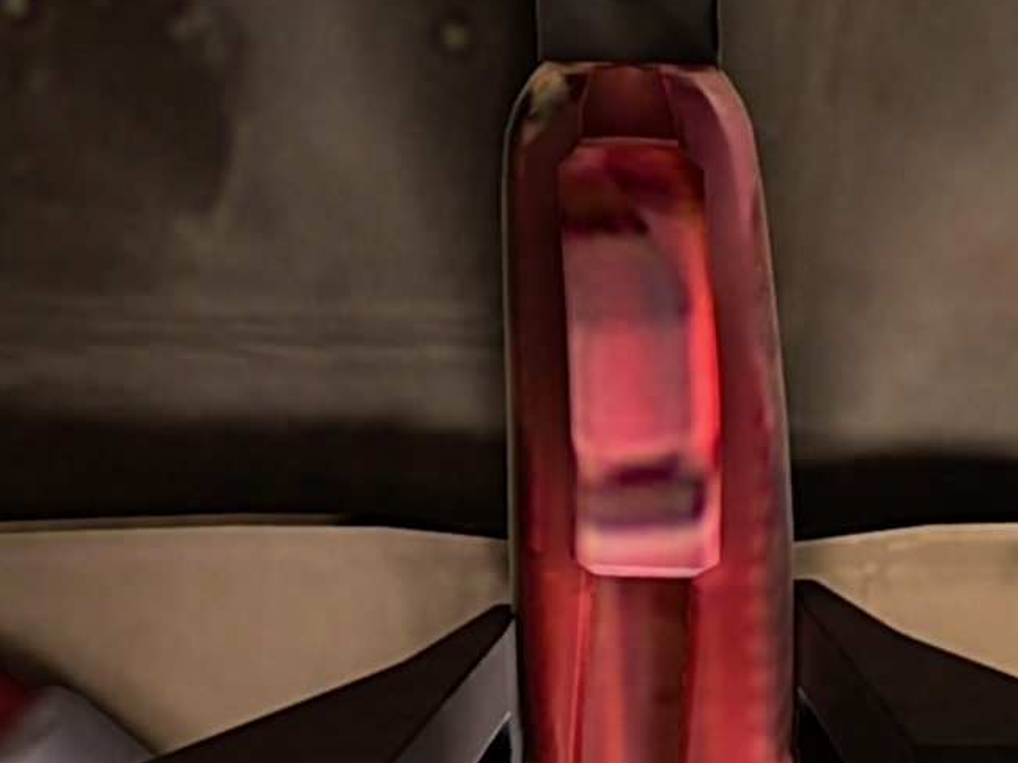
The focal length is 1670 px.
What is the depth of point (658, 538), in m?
0.17
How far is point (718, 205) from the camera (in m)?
0.16
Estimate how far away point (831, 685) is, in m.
0.15
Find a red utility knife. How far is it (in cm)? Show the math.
Pixel: (593, 401)
Edge pixels: (502, 188), (761, 183)
Span in pixels = √((761 − 502)² + (188 − 183)²) = 259 px
Real span ≈ 2.5 cm
Distance = focal length × real span ÷ span in pixels = 1670 × 2.5 ÷ 259 = 16.1 cm
